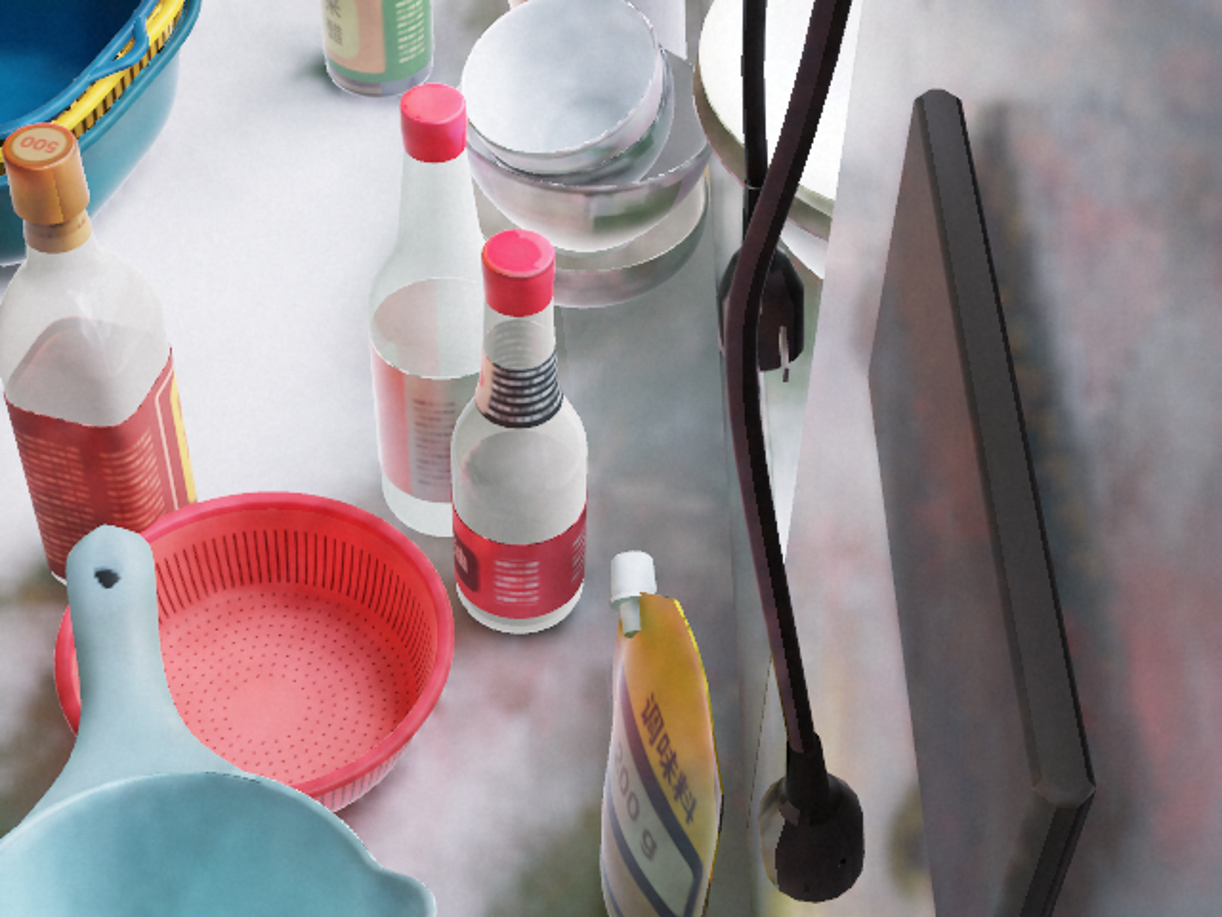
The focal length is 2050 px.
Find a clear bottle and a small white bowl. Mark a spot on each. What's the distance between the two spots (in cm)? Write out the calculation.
Clear bottle: at (537, 581), depth ≈ 94.2 cm
Small white bowl: at (558, 65), depth ≈ 107.9 cm
Difference in the image plane ≈ 26.4 cm
Depth difference = 107.9 − 94.2 = 13.7 cm
Distance = √(difference in the image plane² + depth difference²) = √(26.4² + 13.7²) = 29.7 cm
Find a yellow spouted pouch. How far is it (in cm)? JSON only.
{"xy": [653, 860], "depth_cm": 79.1}
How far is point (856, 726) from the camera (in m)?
0.573
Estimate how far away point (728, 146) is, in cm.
82.3
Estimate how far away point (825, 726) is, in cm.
63.9
